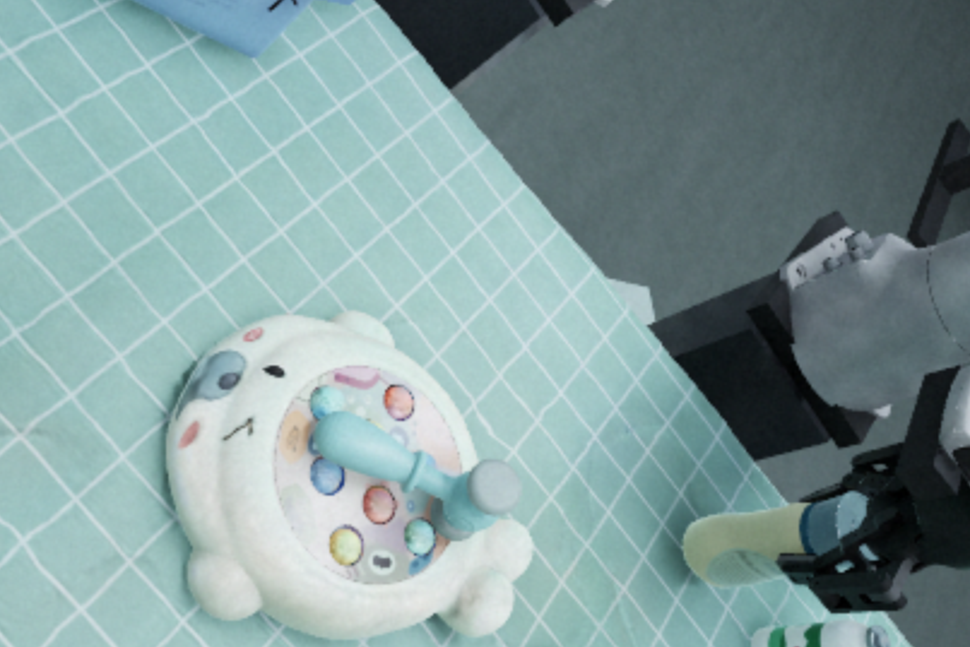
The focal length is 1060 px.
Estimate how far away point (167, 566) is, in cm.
62.1
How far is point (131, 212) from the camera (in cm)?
67.8
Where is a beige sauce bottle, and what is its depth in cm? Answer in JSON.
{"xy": [732, 561], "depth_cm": 80.0}
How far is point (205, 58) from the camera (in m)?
0.750
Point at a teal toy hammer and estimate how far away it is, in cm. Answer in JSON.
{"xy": [458, 520], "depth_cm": 64.6}
